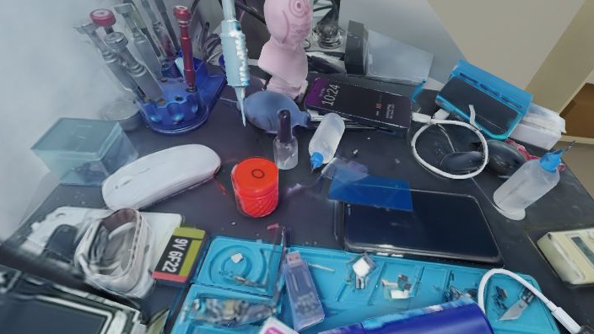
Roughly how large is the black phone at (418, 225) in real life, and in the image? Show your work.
Actual size ~ 14.9 cm
Opposite edges: (343, 216), (491, 234)
Size in pixels = sqrt((491 - 343)**2 + (234 - 216)**2) = 149 px
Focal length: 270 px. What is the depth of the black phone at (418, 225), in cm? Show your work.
Distance = focal length * actual size / size in pixels = 270 * 14.9 / 149 = 27.0 cm
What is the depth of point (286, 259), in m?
0.234
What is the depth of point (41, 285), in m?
0.162
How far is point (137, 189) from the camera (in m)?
0.259
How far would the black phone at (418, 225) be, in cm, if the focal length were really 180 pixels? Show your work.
Distance = focal length * actual size / size in pixels = 180 * 14.9 / 149 = 18.0 cm
